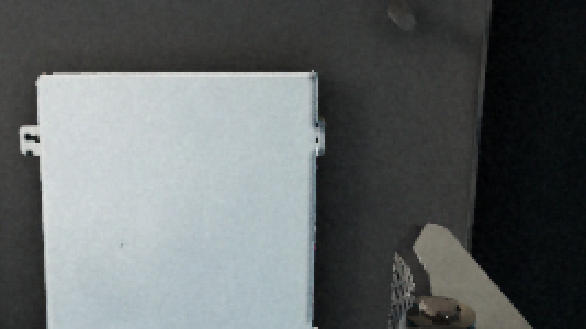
- the silver drive caddy near (x=181, y=178) distance from lens: 33.2 centimeters.
- distance camera to pixel (x=143, y=23): 32.2 centimeters.
- line length pixel (x=510, y=227) to pixel (x=246, y=213): 7.5 centimeters.
- distance from the silver drive caddy near (x=181, y=178) to pixel (x=143, y=23): 4.3 centimeters.
- true distance pixel (x=9, y=297) to pixel (x=222, y=104): 8.4 centimeters.
